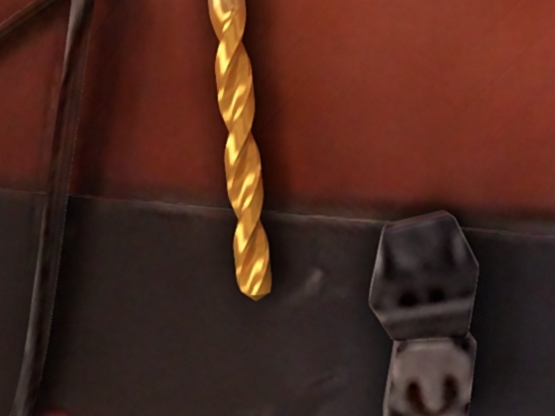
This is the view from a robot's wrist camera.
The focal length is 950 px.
(1) Checking: how far is the small dark grey block at [438, 286] from the thin reddish-brown rod at [16, 24]?
Solution: 9.6 centimetres
(2) From where this photo was taken, how far away is the cord at [73, 59]?
Solution: 18.6 centimetres
(3) Camera-to-thin reddish-brown rod at [16, 24] range?
Solution: 19.1 centimetres
(4) What's the length of the vector from the point at [308, 359] to the point at [290, 274]?
Solution: 1.8 centimetres
(5) What distance is the small dark grey block at [438, 286] from the camera at?
Solution: 18.1 centimetres
